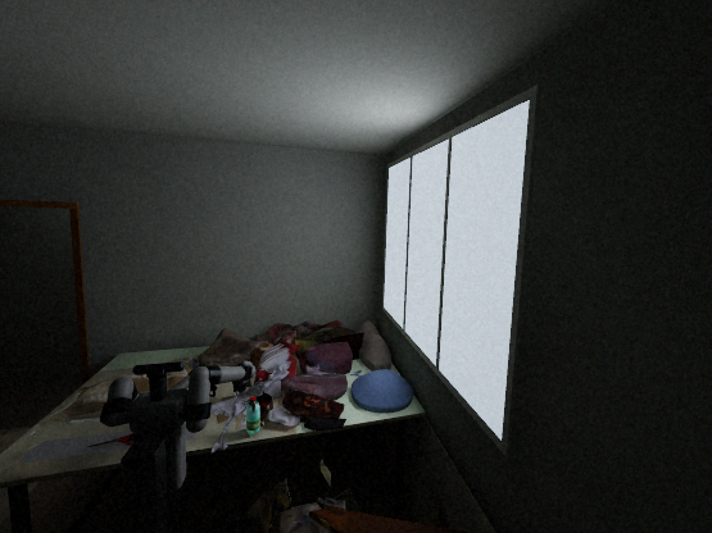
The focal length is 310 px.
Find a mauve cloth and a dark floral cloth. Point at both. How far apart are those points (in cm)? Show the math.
Mauve cloth: at (332, 363), depth ≈ 228.4 cm
Dark floral cloth: at (302, 406), depth ≈ 183.7 cm
Difference in the image plane ≈ 14.0 cm
Depth difference = 228.4 - 183.7 = 44.7 cm
Distance = √(difference in the image plane² + depth difference²) = √(14.0² + 44.7²) = 46.8 cm
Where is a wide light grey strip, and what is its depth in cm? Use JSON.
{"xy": [67, 443], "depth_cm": 157.9}
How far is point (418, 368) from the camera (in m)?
2.102
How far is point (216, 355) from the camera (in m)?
2.299
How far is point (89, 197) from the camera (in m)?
2.441
